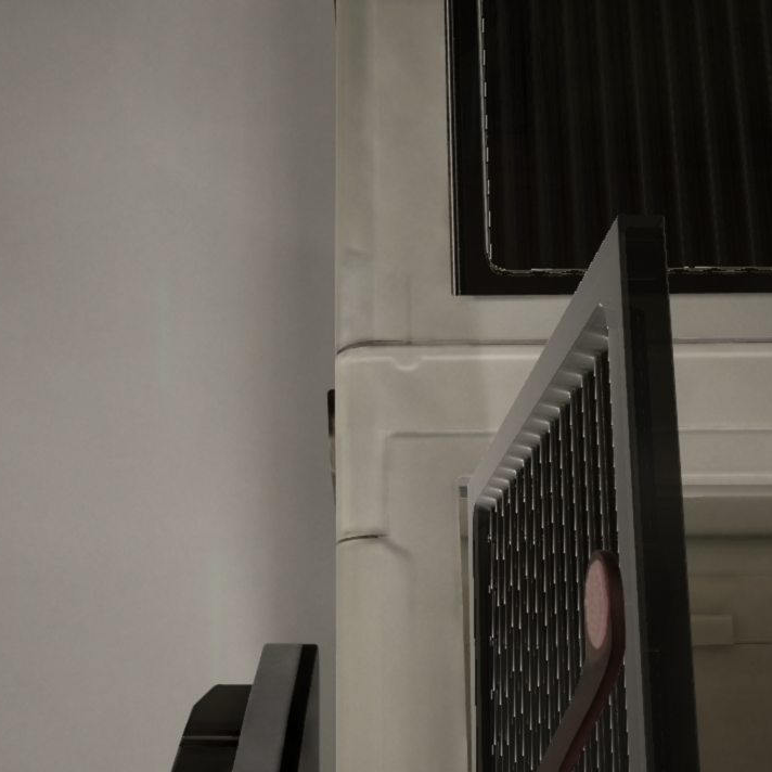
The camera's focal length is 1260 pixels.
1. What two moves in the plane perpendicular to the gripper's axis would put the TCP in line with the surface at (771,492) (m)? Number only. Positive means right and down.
(+0.091, +0.050)
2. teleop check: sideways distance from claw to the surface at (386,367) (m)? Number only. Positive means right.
-0.032
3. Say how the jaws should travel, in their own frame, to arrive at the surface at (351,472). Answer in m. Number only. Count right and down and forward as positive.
(-0.043, +0.042, +0.228)
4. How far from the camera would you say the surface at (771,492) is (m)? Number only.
0.400
